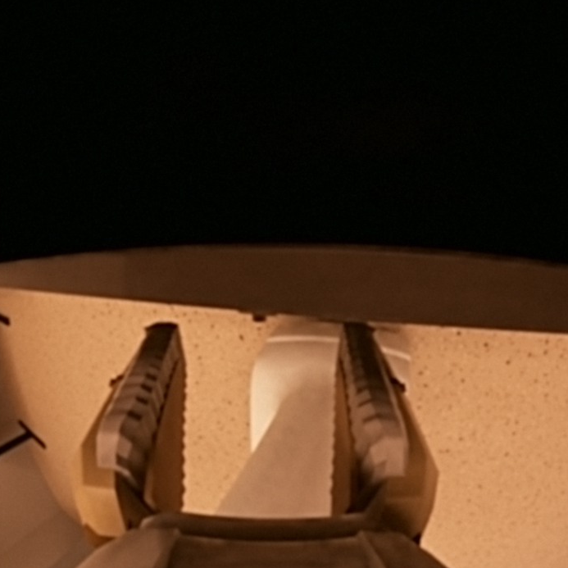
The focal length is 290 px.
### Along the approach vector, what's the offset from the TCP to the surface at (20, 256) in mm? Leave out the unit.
79

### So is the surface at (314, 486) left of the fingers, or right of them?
right

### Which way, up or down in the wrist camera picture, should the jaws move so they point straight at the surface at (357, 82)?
up

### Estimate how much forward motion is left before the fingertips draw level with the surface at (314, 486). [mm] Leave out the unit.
52

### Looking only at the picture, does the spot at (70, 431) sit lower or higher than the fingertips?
lower

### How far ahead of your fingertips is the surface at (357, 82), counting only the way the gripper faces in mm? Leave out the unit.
86

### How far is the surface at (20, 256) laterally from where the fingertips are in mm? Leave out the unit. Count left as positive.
227

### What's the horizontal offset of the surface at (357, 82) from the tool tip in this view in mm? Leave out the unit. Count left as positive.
-63

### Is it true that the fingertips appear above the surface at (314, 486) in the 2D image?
yes

